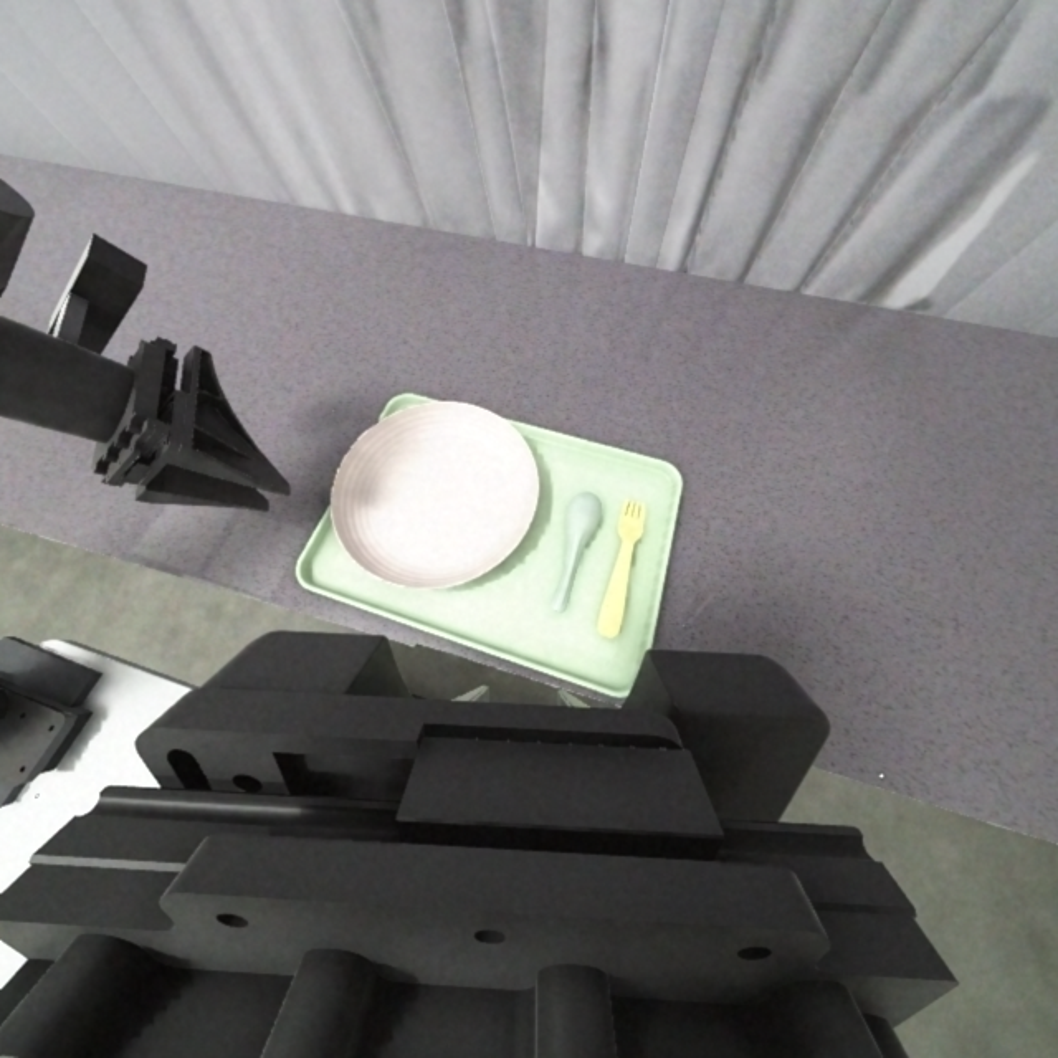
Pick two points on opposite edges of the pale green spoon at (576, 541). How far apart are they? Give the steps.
Physical span ≈ 13.7 cm
Edges: (559, 611), (589, 491)
Span in the image = √((589 - 559)² + (611 - 491)²) = 124 px
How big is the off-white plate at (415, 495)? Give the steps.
Physical span ≈ 22.3 cm
Edges: (362, 568), (507, 423)
Span in the image = √((507 - 362)² + (568 - 423)²) = 205 px
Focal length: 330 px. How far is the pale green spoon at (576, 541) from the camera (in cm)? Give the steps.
Distance from the camera = focal length · physical span / span in the image = 330 · 13.7 / 124 = 36.5 cm
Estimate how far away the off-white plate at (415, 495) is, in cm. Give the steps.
Distance from the camera = focal length · physical span / span in the image = 330 · 22.3 / 205 = 35.9 cm
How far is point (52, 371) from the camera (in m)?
0.195
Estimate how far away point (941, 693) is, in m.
0.318
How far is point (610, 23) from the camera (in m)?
0.347
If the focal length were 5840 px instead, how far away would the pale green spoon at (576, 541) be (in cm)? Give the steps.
Distance from the camera = focal length · physical span / span in the image = 5840 · 13.7 / 124 = 645.2 cm
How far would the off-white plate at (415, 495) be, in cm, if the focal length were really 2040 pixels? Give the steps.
Distance from the camera = focal length · physical span / span in the image = 2040 · 22.3 / 205 = 221.9 cm
